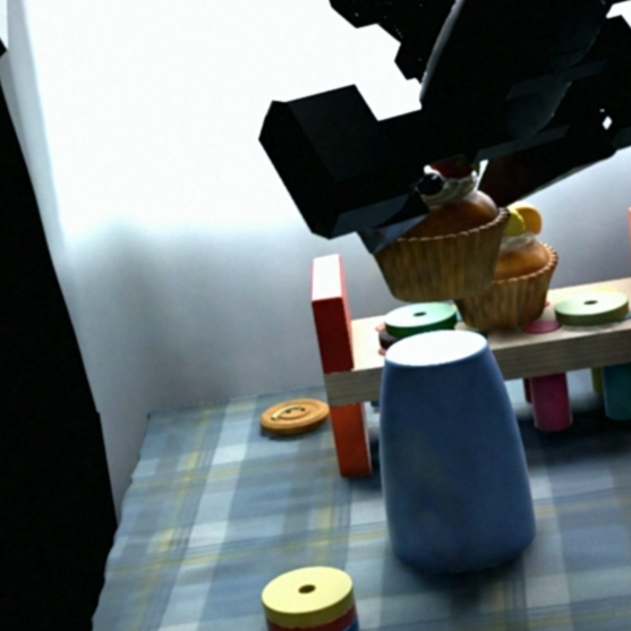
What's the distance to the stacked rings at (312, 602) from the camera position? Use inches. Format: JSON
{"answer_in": 25.7}

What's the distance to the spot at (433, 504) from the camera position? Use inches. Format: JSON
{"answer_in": 27.5}

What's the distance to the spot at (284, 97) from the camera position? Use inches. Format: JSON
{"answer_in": 22.9}

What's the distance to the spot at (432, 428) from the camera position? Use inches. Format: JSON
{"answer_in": 27.1}

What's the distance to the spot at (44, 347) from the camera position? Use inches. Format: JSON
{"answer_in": 44.6}

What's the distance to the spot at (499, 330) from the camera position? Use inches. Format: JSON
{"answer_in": 33.1}

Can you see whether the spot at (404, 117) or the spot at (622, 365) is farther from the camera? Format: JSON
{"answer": "spot at (622, 365)"}

